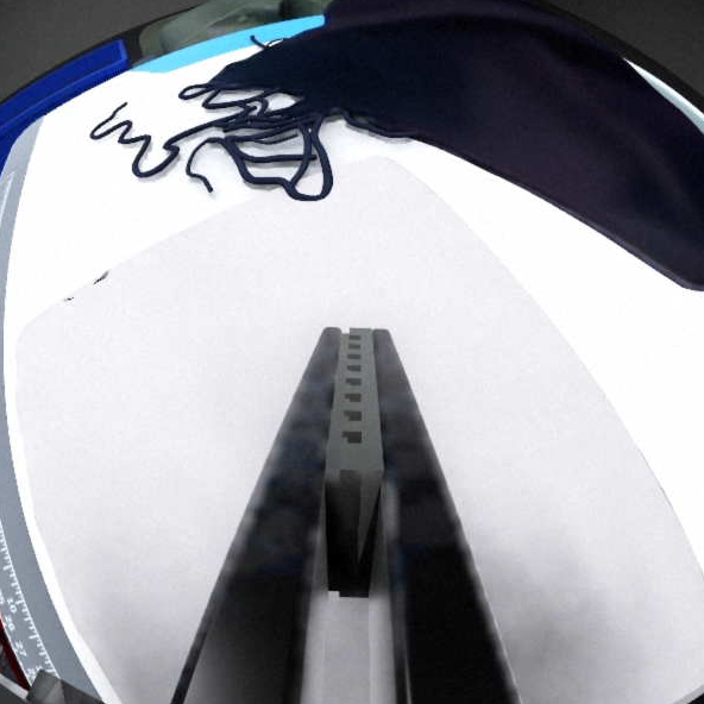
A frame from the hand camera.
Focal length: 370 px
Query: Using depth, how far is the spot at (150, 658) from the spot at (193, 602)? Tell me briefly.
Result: About 1.0 inches, straight-line.
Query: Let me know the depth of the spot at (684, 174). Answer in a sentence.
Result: The spot at (684, 174) sits about 5.4 inches away.
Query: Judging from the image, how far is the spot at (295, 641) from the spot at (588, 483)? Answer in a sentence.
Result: I'd say 3.9 inches.
